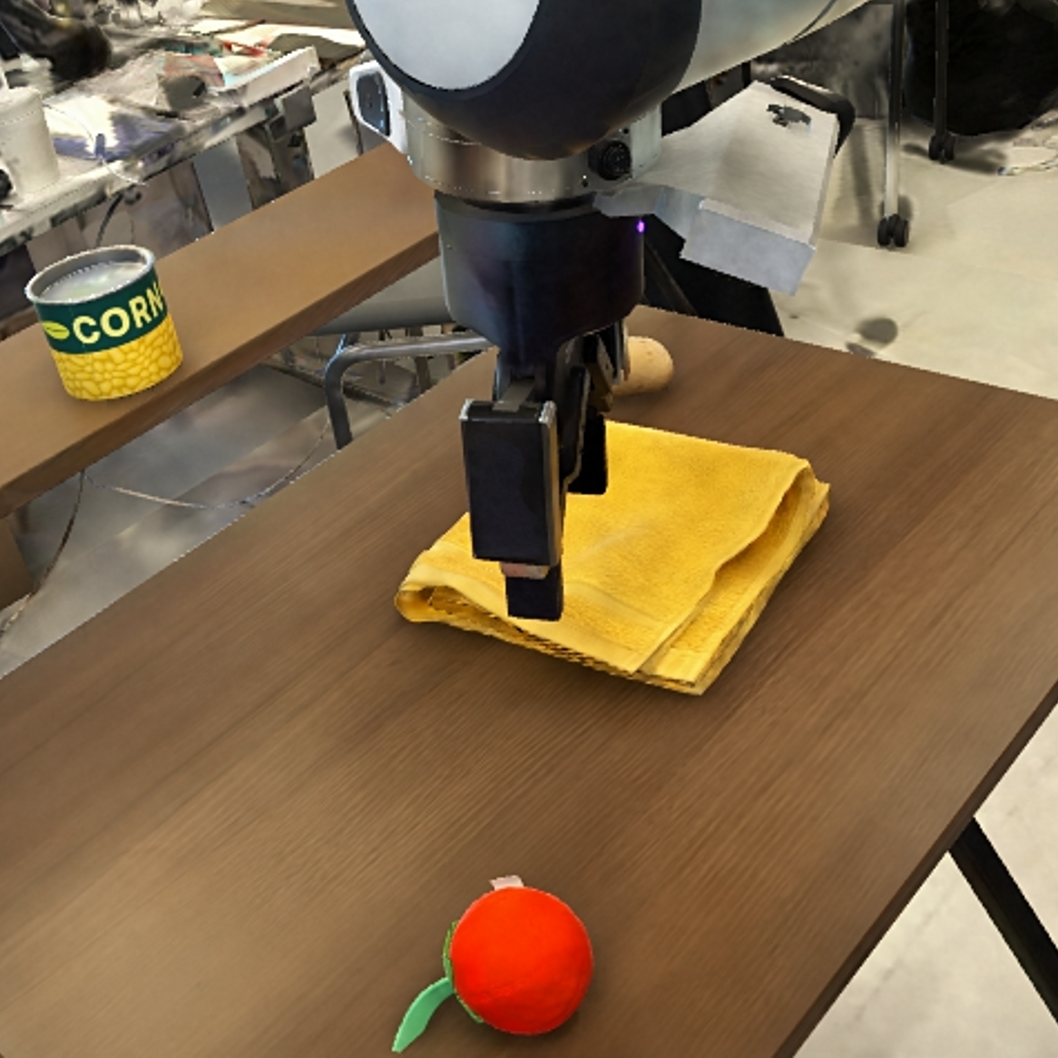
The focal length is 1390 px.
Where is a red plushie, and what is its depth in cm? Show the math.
Location: (549, 954)
Opposite edges: (443, 957), (565, 1020)
Size in the image = √((565 - 443)² + (1020 - 957)²) = 137 px
True size ≈ 4.9 cm
Distance from the camera = focal length · true size / size in the image = 1390 · 4.9 / 137 = 49.7 cm
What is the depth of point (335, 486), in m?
0.848
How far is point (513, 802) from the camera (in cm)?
60.8
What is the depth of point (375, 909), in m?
0.572
